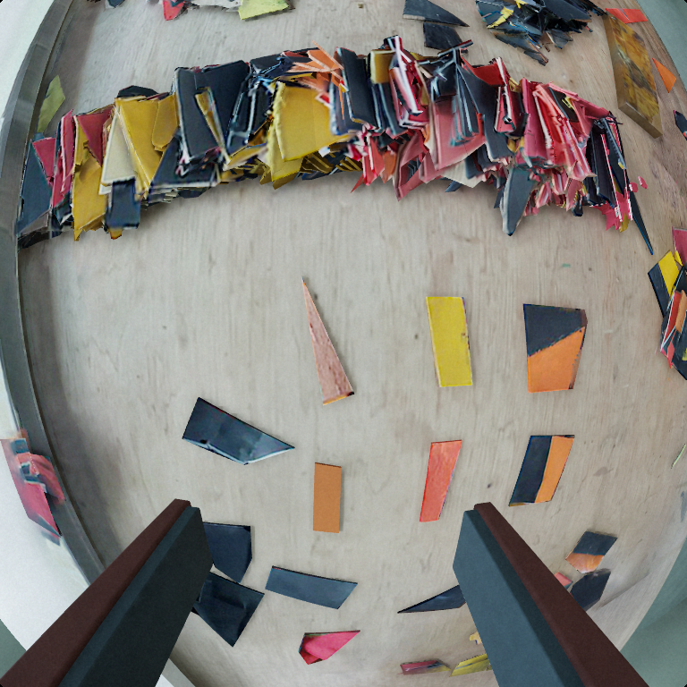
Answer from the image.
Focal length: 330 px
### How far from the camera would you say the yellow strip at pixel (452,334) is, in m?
0.181 m.

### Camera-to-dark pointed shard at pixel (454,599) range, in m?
0.205 m.

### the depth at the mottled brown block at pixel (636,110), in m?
0.152 m.

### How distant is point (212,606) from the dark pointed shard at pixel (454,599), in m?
0.202 m.

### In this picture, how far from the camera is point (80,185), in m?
0.142 m.

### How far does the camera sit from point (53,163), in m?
0.135 m.

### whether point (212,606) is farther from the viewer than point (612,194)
Yes.

